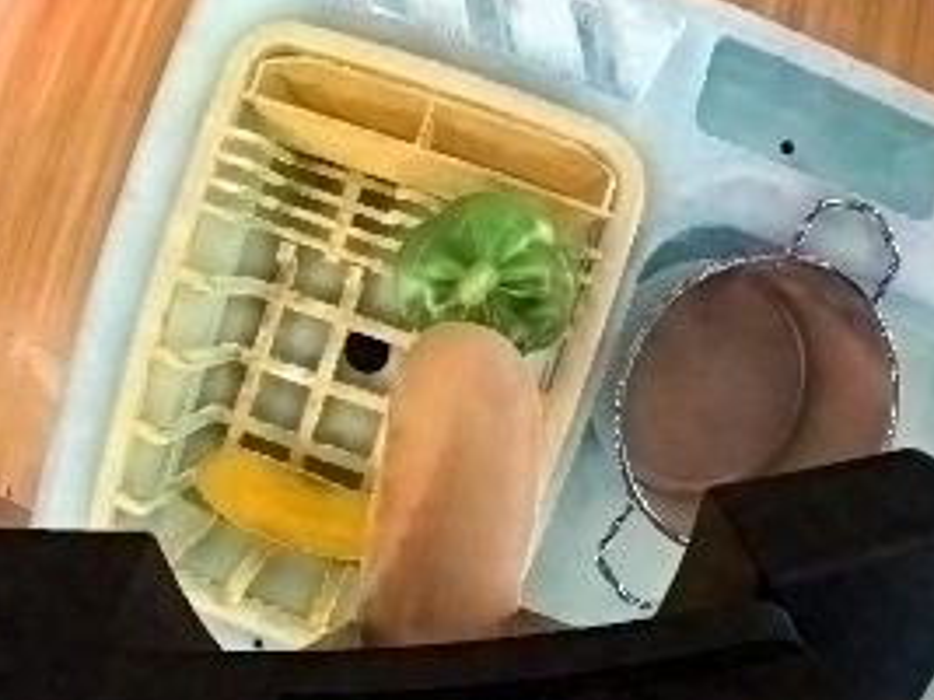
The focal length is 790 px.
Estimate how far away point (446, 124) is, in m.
0.241
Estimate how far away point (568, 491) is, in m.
0.286
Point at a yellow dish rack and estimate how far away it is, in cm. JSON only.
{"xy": [473, 152], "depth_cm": 25.6}
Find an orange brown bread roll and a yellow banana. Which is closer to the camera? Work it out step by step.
Orange brown bread roll: at (435, 477), depth ~ 13.9 cm
Yellow banana: at (299, 498), depth ~ 25.3 cm
Compare the depths: 13.9 < 25.3
Closer: orange brown bread roll
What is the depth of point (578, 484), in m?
0.286
